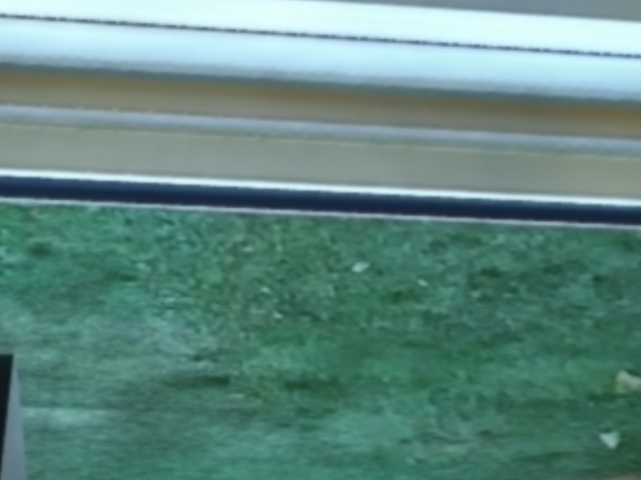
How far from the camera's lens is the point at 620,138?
18.42 inches

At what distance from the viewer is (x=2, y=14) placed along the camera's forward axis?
0.408 m

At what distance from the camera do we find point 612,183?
0.477m

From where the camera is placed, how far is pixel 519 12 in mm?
423

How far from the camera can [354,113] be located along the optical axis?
0.450 meters

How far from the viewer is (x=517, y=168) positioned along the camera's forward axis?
47.2cm

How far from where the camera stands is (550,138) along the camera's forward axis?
0.465 meters

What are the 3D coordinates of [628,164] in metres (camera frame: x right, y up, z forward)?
(0.089, 0.022, 0.481)

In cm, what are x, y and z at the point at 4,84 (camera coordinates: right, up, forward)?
(-8.4, 4.1, 42.9)

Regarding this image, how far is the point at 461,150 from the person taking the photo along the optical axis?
0.469m

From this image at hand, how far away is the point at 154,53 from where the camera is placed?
1.414 feet

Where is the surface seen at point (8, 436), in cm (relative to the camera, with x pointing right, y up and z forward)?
(-2.6, -1.7, 13.8)
